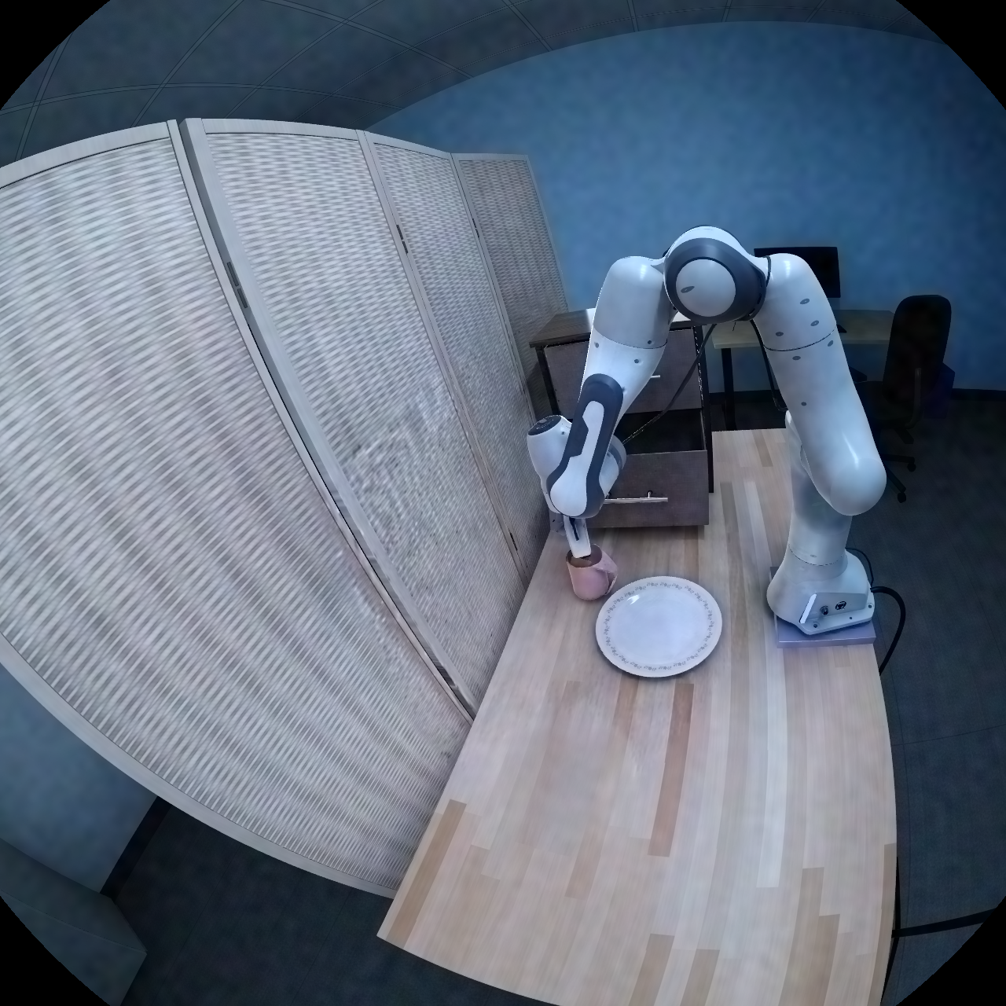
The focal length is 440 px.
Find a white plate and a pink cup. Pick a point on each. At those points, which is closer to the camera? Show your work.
White plate: at (689, 619), depth ~ 80.4 cm
Pink cup: at (594, 578), depth ~ 89.9 cm
Depths: 80.4 < 89.9
Answer: white plate
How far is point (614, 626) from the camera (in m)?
0.845
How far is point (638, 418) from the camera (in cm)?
114.4
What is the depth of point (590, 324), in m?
1.025
